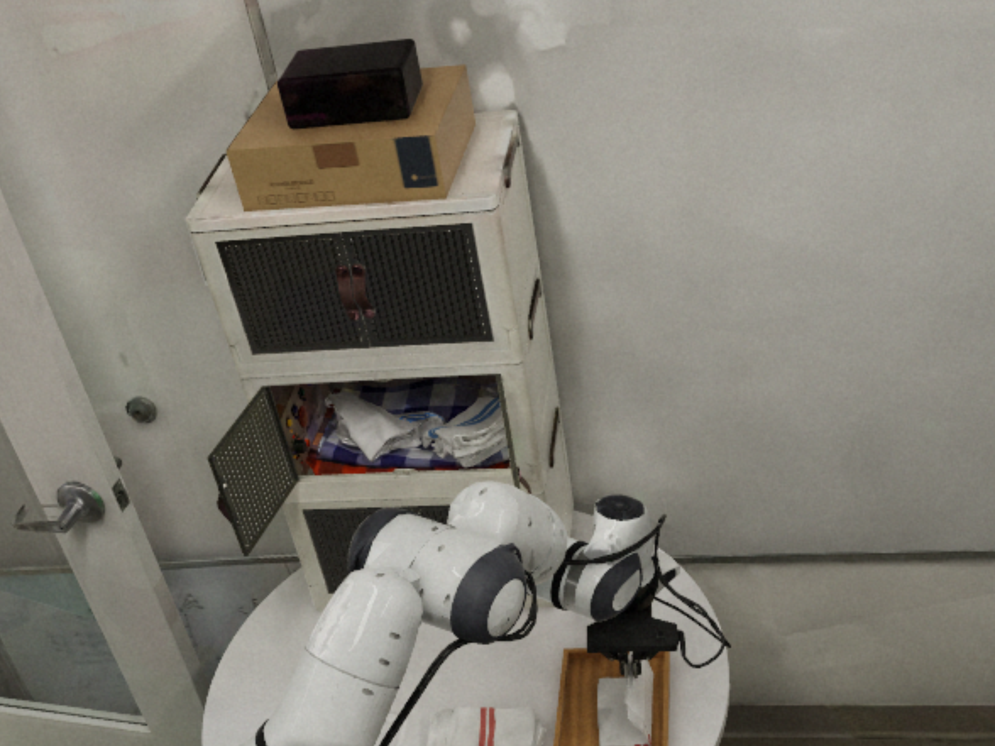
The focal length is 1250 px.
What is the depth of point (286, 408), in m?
2.13
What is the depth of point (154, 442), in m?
2.54
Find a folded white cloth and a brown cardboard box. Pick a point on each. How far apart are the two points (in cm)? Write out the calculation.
Folded white cloth: at (626, 707), depth ≈ 202.9 cm
Brown cardboard box: at (266, 164), depth ≈ 177.3 cm
Gap across the image ≈ 98.4 cm
Depth gap = 202.9 - 177.3 = 25.6 cm
Straight-line distance = √(gap across the image² + depth gap²) = √(98.4² + 25.6²) = 101.7 cm
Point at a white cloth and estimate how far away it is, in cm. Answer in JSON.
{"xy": [383, 432], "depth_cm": 212.7}
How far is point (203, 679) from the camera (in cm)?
258.8
